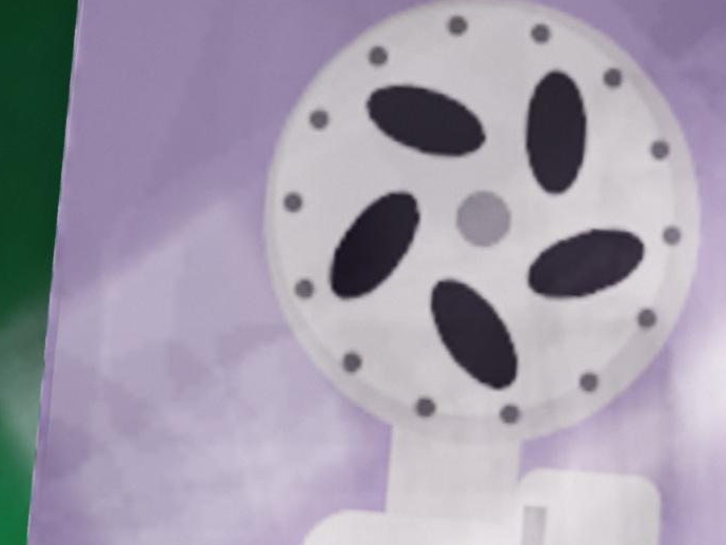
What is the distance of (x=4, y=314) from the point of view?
17.6 cm

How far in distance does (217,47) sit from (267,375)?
1.43 inches

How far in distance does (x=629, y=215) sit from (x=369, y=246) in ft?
0.095

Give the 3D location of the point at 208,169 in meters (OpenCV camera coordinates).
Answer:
(-0.017, -0.011, 0.110)

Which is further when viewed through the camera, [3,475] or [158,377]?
[3,475]

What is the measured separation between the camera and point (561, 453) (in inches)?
4.34

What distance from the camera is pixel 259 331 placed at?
110 millimetres

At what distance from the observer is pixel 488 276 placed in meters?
0.110

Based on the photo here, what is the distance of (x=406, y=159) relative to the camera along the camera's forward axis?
110mm

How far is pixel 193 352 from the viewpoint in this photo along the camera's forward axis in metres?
0.110

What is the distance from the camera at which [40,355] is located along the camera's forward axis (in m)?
0.176

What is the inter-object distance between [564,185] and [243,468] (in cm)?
4.7

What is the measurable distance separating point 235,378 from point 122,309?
0.014 metres

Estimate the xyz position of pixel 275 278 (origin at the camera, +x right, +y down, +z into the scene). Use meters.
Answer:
(-0.010, 0.001, 0.110)

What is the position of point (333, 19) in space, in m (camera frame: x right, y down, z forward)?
(-0.003, -0.028, 0.110)

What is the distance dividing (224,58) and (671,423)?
6.3 centimetres

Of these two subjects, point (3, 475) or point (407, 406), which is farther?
point (3, 475)

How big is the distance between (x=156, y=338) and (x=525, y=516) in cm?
4.5

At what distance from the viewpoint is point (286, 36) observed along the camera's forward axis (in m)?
0.110

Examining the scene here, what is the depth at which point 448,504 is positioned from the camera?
4.33 inches
